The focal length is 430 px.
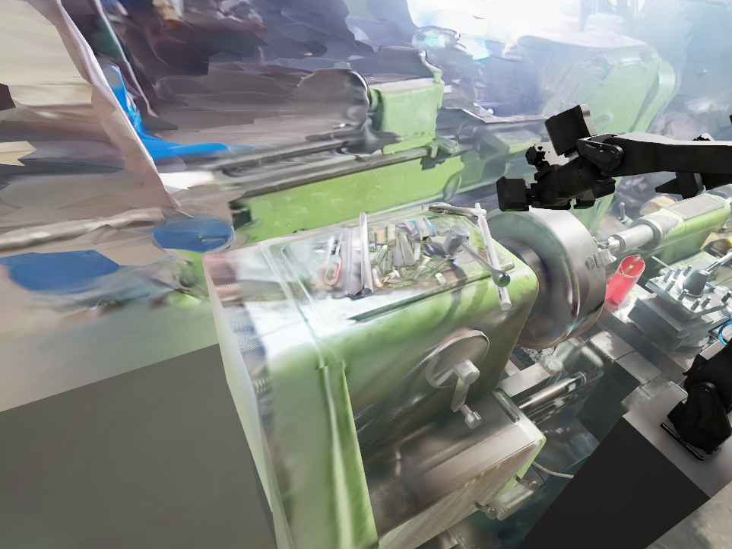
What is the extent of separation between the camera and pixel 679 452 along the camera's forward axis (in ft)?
2.097

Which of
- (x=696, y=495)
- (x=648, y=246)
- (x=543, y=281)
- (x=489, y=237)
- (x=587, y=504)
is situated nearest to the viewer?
(x=696, y=495)

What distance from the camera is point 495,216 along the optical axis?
117.7 centimetres

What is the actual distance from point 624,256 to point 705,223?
260 mm

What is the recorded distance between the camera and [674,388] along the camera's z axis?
732 millimetres

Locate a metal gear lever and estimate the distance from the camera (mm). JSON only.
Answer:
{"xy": [454, 237], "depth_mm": 935}

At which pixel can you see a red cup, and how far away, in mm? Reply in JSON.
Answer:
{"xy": [628, 271], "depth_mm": 1338}

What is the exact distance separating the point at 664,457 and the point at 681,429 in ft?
0.167

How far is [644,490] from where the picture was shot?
26.72 inches

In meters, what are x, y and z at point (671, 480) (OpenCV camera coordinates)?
(0.453, 0.303, 0.634)

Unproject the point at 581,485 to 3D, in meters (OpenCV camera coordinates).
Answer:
(0.403, 0.390, 0.797)

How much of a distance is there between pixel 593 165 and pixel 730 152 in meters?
0.174

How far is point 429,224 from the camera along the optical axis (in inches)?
39.83

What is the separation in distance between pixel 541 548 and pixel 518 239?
719mm

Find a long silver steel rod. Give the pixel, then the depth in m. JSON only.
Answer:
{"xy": [369, 289], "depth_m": 0.817}

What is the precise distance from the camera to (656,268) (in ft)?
4.963

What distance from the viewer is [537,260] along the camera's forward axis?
1072mm

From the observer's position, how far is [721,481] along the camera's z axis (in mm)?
609

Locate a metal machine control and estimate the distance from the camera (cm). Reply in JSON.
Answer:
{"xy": [462, 364], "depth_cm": 90.7}

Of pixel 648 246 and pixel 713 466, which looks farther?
pixel 648 246

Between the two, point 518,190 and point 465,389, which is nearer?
point 518,190
